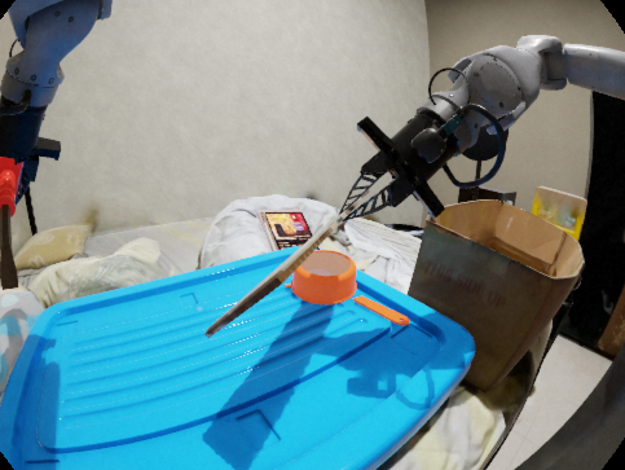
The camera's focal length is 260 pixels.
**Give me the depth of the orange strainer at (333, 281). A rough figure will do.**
Close to 43 cm.

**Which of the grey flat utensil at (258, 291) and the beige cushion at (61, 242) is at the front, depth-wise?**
Pretty sure it's the grey flat utensil.

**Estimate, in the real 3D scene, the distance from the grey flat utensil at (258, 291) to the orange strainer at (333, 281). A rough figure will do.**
About 30 cm apart.

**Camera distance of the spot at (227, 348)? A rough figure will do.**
Its depth is about 33 cm.

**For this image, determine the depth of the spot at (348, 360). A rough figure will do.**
It's roughly 33 cm from the lens.

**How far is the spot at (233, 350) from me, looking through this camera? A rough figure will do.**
About 33 cm.

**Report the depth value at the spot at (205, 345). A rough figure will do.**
Somewhere near 33 cm.

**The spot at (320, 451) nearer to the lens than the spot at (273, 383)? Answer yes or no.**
yes

